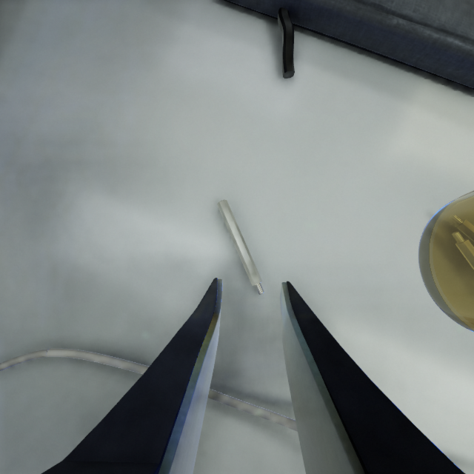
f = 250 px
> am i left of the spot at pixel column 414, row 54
yes
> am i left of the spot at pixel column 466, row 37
yes
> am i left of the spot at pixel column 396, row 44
yes
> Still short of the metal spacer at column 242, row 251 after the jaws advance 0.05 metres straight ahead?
no
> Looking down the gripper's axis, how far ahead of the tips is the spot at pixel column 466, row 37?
9 centimetres
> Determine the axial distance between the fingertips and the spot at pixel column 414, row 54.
10 centimetres
